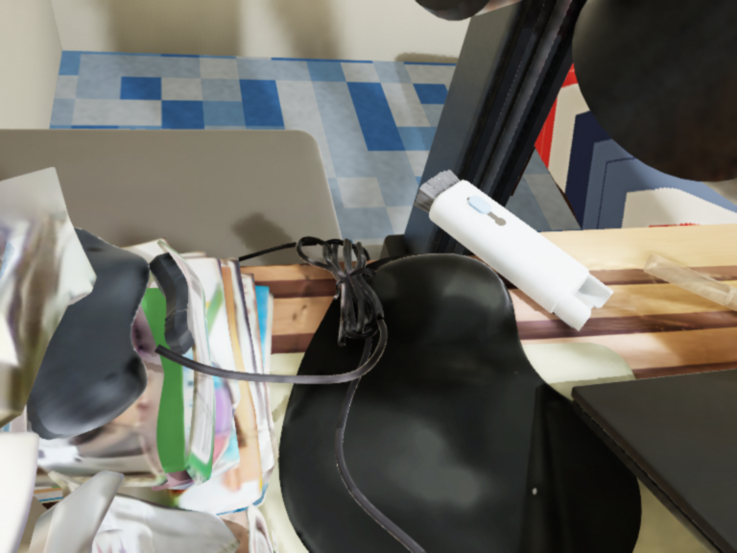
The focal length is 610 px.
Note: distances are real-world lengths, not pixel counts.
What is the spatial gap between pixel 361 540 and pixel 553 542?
9.4 centimetres

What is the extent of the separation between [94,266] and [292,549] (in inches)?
5.99

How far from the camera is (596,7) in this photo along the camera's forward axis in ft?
0.44

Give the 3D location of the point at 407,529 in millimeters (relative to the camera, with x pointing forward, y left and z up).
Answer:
(287, -18, -119)

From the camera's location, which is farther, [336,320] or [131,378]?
[336,320]

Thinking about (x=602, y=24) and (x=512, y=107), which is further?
(x=512, y=107)

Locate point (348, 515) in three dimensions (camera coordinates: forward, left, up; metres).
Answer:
(0.286, 0.009, -0.112)

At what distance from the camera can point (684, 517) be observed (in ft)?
0.83

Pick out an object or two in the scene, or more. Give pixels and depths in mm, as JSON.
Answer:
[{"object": "bundled black cord", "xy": [355, 280], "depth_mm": 349}, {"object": "clear slender tube", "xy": [659, 263], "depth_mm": 418}, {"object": "white cleaning brush", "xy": [513, 248], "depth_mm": 387}]

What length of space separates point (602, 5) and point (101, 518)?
0.537 feet

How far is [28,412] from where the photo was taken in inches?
9.25

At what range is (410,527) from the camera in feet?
0.94

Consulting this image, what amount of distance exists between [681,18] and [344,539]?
0.25 metres

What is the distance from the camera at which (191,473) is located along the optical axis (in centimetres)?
24.3

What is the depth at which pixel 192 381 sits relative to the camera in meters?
0.29

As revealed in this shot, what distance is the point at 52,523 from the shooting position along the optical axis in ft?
0.46

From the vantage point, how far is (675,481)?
263 mm

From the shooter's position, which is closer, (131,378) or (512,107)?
(131,378)
